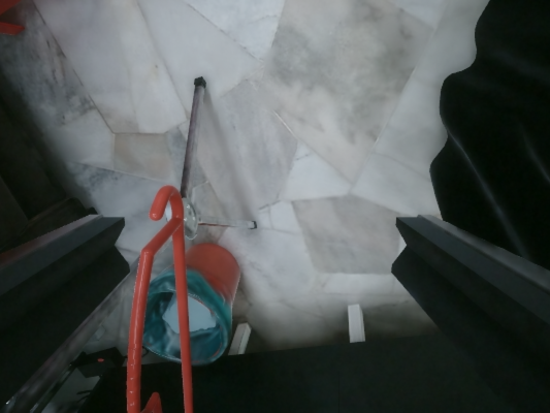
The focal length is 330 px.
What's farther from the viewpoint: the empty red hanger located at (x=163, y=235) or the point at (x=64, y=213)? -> point at (x=64, y=213)
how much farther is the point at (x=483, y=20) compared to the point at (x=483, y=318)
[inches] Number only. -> 20.7
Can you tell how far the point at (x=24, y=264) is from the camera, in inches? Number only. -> 2.8
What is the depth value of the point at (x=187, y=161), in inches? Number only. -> 27.3
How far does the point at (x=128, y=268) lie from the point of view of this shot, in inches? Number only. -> 4.5
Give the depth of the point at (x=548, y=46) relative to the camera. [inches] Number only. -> 16.3
